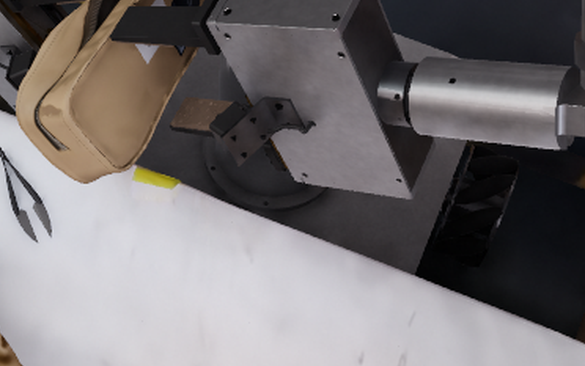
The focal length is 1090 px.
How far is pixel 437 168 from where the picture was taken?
1.53 metres

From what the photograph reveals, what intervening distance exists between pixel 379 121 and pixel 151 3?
18.8 centimetres

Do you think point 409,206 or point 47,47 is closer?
point 47,47

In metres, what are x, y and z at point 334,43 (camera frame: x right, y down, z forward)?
(0.022, -0.073, 0.569)

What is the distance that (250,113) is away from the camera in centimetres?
63.5

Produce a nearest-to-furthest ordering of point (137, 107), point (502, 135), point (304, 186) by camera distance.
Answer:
point (502, 135)
point (137, 107)
point (304, 186)

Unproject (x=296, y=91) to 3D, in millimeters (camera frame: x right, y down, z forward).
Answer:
(2, -52, 621)

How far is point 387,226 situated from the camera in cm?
148.1

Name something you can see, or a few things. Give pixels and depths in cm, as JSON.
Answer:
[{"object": "tan zippered pouch", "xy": [66, 96], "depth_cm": 65.7}, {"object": "dark thread snips", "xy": [38, 208], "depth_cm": 96.8}]

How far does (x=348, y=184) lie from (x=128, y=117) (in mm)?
148

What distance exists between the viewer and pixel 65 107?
0.66 meters

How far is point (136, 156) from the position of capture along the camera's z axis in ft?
2.34

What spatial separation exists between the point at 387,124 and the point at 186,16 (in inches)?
5.41

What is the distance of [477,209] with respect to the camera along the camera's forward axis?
5.551 feet

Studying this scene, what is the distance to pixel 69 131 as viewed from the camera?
26.40 inches

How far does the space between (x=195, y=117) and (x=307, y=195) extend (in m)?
0.76

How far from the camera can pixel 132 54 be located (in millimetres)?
701

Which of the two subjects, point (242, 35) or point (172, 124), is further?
point (172, 124)
